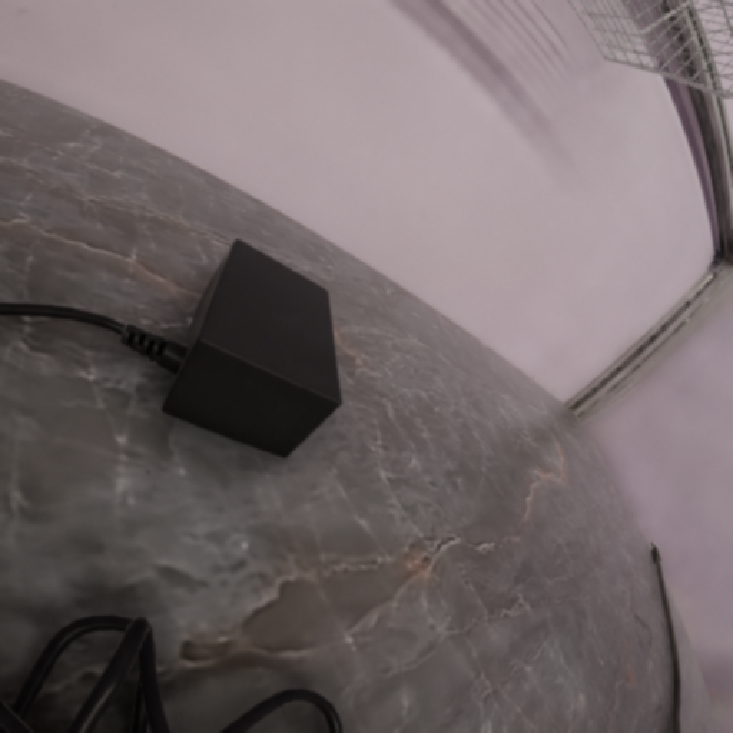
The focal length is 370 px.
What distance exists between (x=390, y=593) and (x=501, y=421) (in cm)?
17.1

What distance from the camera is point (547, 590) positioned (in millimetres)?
131

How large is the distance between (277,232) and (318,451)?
5.34 inches

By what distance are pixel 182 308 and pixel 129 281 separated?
0.063 ft

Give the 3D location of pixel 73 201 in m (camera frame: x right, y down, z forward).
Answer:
(-0.104, -0.059, 0.095)

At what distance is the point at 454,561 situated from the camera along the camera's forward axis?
0.109m

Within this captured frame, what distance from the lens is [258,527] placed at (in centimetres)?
7.5

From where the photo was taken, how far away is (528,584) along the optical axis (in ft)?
0.412

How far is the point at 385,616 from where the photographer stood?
0.256 feet

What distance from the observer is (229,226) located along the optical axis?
0.160 m

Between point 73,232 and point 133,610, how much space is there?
108mm

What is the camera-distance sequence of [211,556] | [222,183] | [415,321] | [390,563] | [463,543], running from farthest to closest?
[415,321]
[222,183]
[463,543]
[390,563]
[211,556]

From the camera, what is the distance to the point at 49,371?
60mm

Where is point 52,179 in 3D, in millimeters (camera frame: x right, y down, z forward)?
(-117, -69, 92)

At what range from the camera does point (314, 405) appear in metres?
0.082

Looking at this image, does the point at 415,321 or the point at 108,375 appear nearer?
the point at 108,375

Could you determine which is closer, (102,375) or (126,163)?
(102,375)
